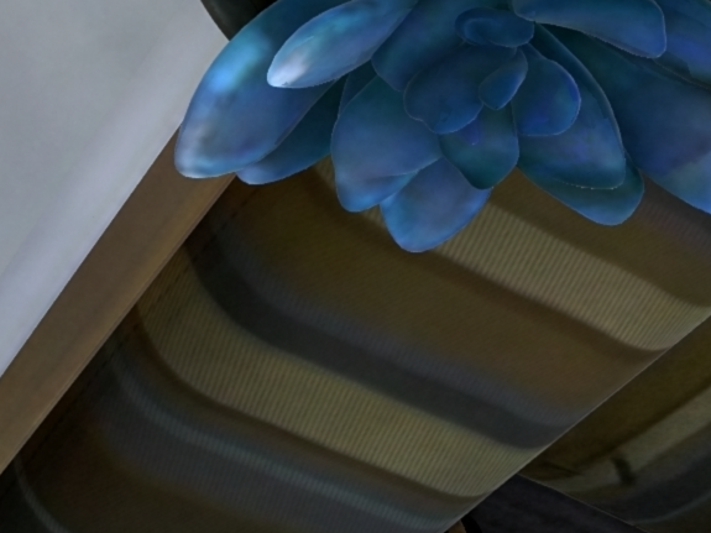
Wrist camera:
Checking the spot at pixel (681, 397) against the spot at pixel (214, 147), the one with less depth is the spot at pixel (214, 147).
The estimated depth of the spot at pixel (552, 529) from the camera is 1385 mm.
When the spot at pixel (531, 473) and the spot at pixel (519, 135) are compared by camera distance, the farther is the spot at pixel (531, 473).
